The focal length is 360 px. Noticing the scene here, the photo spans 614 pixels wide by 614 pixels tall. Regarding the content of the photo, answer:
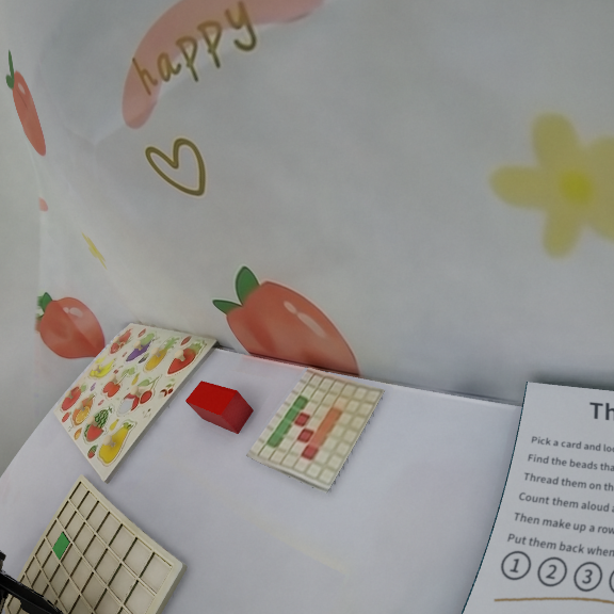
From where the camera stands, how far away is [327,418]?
0.270m

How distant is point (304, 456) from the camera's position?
24.9cm

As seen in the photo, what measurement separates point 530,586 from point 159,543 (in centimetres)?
26.6

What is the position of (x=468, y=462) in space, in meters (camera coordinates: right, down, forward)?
(0.101, 0.097, 0.194)

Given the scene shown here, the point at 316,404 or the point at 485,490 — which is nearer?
the point at 485,490

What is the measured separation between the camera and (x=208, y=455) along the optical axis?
29.1 centimetres

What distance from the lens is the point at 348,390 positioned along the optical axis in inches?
11.19

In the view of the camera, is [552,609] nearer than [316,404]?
Yes

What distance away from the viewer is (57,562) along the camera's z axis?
0.786ft

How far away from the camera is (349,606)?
0.151m

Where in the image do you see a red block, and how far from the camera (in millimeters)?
(225, 403), 292 millimeters

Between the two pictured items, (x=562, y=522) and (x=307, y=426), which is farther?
(x=307, y=426)

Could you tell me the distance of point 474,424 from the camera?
213 millimetres

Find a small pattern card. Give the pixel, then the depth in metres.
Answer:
[308,451], 0.252 metres

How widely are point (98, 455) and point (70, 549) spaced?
118mm

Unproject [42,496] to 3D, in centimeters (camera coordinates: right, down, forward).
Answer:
(-35.8, 23.6, 33.7)

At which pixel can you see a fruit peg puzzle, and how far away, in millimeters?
[104, 473], 316 millimeters

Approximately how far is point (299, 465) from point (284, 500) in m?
0.029

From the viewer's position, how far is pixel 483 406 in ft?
0.724

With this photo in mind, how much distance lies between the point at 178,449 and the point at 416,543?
23.6 cm
